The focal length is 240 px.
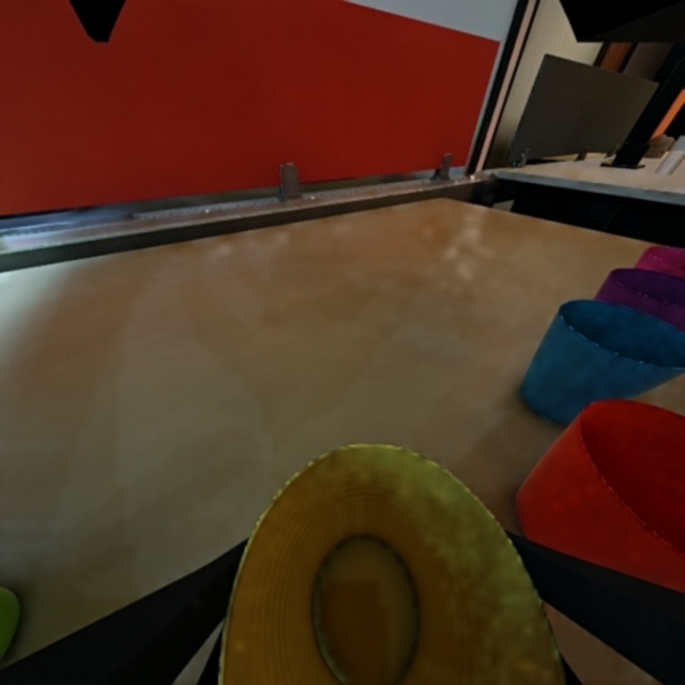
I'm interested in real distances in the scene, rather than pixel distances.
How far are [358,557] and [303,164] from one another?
775 millimetres

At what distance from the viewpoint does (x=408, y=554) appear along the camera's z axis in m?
0.12

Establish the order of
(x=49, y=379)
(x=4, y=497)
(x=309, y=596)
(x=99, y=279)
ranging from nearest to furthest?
(x=309, y=596), (x=4, y=497), (x=49, y=379), (x=99, y=279)

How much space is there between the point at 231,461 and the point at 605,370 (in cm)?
27.1

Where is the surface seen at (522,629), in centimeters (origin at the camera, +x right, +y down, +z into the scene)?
(4.6, 7.3, 6.0)

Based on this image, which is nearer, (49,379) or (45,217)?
(49,379)

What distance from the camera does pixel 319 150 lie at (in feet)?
2.05

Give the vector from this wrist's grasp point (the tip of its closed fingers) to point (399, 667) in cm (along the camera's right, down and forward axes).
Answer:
(1.4, 6.3, 1.1)

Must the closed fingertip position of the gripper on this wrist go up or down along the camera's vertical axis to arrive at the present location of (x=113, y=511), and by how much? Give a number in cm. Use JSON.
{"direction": "down", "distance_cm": 3.8}

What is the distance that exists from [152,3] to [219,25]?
0.329 ft

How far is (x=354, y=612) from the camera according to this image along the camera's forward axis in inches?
4.38

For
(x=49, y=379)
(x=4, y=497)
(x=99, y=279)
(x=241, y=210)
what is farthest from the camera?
(x=241, y=210)

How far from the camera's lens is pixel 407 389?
234 mm

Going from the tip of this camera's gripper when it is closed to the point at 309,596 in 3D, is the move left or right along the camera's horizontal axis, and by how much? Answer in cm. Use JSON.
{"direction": "left", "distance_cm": 2.6}

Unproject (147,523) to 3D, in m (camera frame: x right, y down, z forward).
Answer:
(-0.127, 0.118, 0.153)

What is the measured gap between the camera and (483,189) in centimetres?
99.0

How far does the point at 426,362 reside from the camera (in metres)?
0.26

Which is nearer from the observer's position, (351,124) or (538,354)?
(538,354)

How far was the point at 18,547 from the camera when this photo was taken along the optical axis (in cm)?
14.4

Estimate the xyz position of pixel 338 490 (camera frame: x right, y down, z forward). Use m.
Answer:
(-0.002, 0.063, 0.101)

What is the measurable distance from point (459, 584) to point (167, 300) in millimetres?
431

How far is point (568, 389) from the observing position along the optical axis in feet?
0.59

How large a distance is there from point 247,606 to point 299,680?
4.5cm

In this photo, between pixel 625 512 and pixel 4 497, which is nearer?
pixel 625 512

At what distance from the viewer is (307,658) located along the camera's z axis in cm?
9.1

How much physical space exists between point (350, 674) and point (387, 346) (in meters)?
0.23

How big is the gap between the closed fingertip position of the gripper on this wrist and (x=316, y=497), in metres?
0.03
